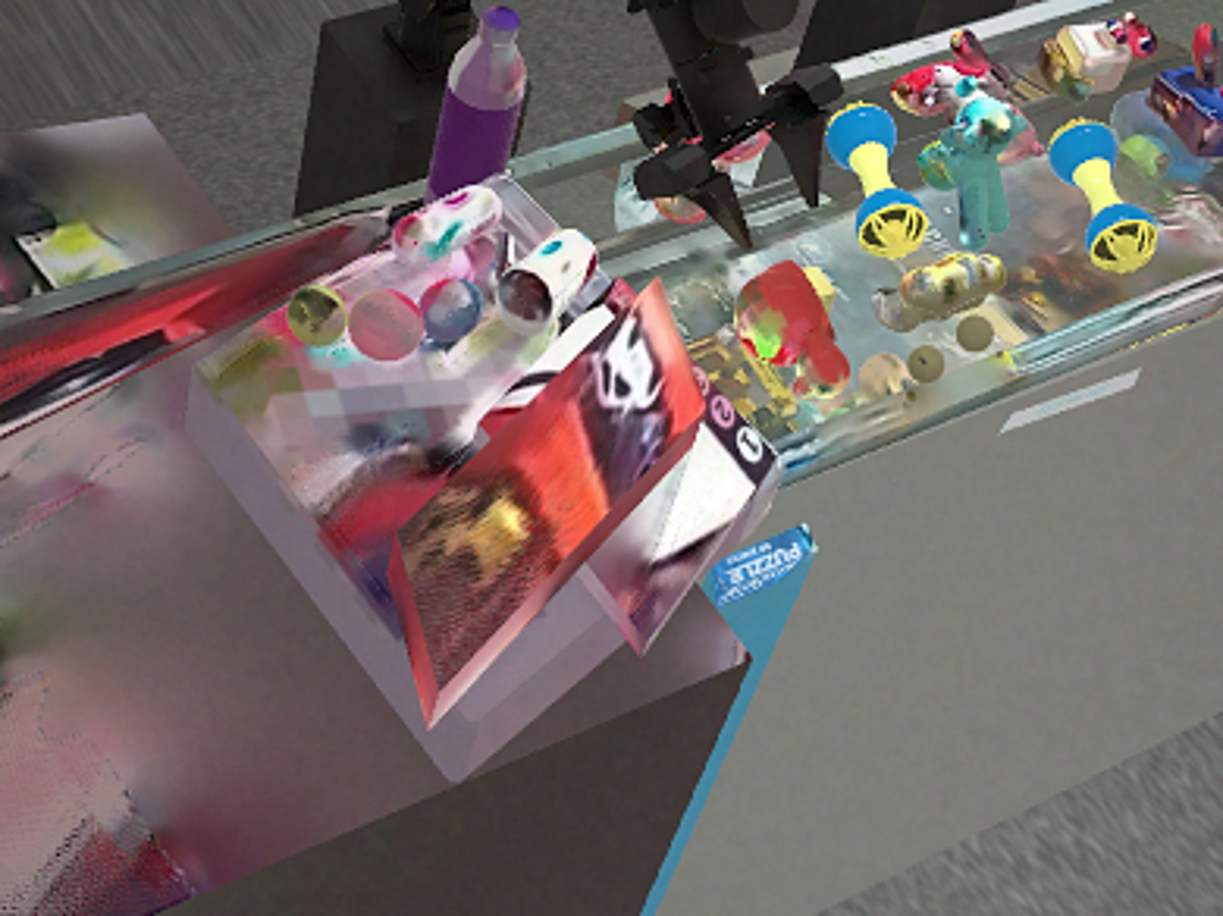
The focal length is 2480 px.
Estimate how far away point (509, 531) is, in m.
1.71
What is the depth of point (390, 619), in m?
1.73
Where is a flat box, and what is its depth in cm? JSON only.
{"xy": [656, 559], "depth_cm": 178.5}
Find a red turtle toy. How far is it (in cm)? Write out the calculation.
Position in the image: (776, 299)
Opposite edges: (758, 276), (819, 398)
Apparent size = sqrt((819 - 758)^2 + (398 - 276)^2) = 136 px
Actual size: about 11.3 cm
Depth = focal length * actual size / apparent size = 2480 * 11.3 / 136 = 206.1 cm
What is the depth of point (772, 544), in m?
2.00
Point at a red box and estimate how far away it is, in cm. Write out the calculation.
Position in the image: (450, 610)
Opposite edges: (483, 448), (594, 552)
Apparent size = sqrt((594 - 483)^2 + (552 - 448)^2) = 152 px
Actual size: about 10.8 cm
Depth = focal length * actual size / apparent size = 2480 * 10.8 / 152 = 176.2 cm
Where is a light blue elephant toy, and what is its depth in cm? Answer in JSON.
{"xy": [986, 211], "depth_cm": 220.6}
